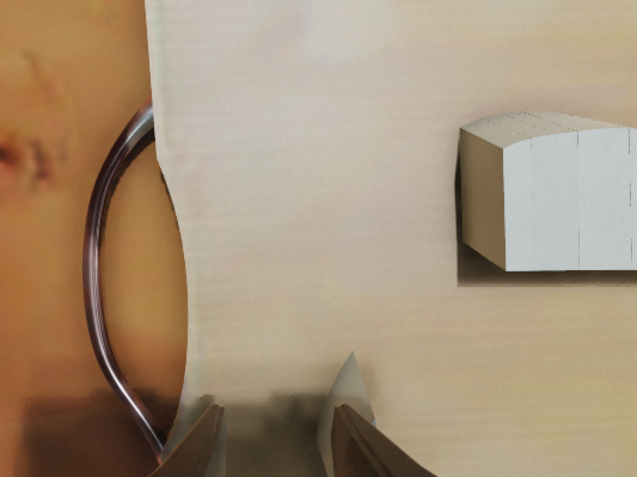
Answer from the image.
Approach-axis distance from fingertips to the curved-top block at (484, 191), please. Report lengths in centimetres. Roughly 5.7 centimetres ahead of the tips.
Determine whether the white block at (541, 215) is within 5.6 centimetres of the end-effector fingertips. Nope.
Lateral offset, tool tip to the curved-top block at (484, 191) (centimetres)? Looks like 5.3 centimetres right.
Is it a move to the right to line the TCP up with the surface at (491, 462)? Yep.
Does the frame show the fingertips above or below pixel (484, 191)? In the frame, the fingertips are below pixel (484, 191).
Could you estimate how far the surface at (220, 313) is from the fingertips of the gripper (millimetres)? 55 millimetres, roughly.
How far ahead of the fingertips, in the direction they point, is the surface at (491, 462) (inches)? 0.9 inches more.
